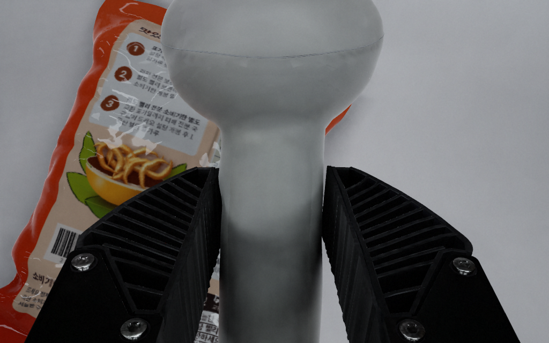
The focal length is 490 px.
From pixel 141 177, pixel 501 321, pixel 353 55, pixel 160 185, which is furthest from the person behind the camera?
pixel 141 177

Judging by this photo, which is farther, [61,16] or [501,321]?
[61,16]

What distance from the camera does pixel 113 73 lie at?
26.3cm

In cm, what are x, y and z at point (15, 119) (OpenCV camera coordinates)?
(-16.4, -3.3, 30.7)

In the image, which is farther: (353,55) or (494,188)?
(494,188)

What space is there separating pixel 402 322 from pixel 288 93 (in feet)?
0.19

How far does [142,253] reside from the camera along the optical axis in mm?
115

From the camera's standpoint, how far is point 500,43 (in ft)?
1.03

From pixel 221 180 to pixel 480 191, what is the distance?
22.2 cm

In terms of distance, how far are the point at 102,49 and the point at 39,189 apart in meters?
0.10

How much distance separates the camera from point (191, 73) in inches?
4.64

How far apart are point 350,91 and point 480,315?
0.205 ft

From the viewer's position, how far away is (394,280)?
0.11 m

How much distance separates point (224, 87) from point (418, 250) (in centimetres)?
6.1

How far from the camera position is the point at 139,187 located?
0.24 metres

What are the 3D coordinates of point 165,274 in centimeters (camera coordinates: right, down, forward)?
(-2.4, 2.2, 10.5)

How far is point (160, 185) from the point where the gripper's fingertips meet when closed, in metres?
0.04

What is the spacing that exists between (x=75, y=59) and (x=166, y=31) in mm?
209

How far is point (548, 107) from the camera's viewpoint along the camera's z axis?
1.013 feet

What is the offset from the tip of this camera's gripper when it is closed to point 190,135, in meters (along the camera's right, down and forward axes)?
(-0.042, -0.028, 0.093)

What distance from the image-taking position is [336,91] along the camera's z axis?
0.405 feet

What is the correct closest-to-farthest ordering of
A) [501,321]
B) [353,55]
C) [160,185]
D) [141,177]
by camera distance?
1. [501,321]
2. [353,55]
3. [160,185]
4. [141,177]

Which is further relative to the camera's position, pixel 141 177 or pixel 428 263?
pixel 141 177

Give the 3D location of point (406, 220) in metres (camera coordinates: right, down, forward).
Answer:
(0.034, 0.013, 0.127)

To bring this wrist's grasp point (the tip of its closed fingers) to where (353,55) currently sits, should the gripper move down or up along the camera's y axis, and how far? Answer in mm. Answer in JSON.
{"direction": "up", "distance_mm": 38}

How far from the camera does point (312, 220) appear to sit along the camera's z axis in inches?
5.18

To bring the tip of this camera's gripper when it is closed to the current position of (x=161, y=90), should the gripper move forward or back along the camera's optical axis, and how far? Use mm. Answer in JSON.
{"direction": "forward", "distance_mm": 105}
